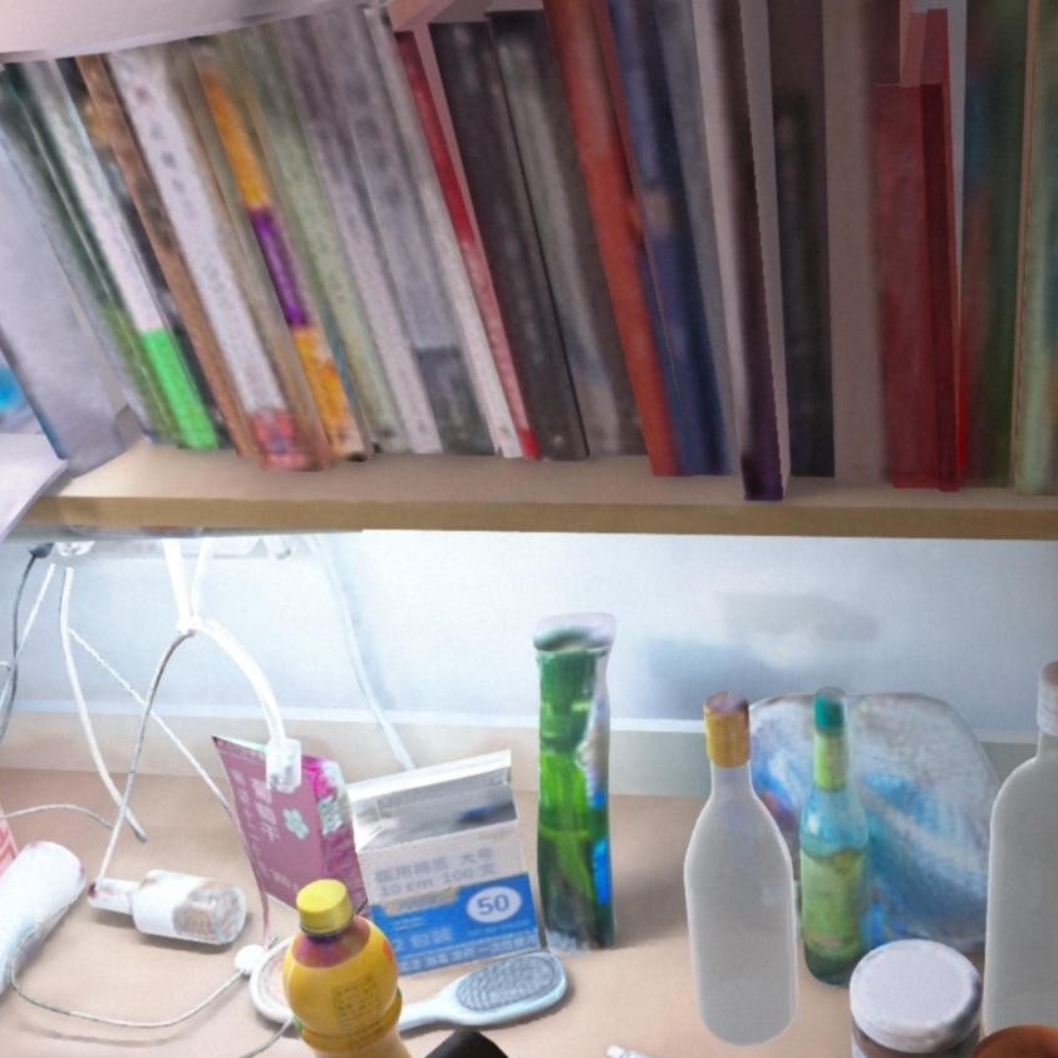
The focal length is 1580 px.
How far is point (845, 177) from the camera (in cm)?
74.1
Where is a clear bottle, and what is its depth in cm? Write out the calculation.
Position in the image: (739, 958)
Edge pixels: (686, 906), (794, 900)
Span in pixels = √((794 - 686)² + (906 - 900)²) = 108 px
Actual span ≈ 7.3 cm
Distance = focal length · actual span / span in pixels = 1580 · 7.3 / 108 = 106.8 cm
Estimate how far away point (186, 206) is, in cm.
79.5
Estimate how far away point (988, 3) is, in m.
0.689
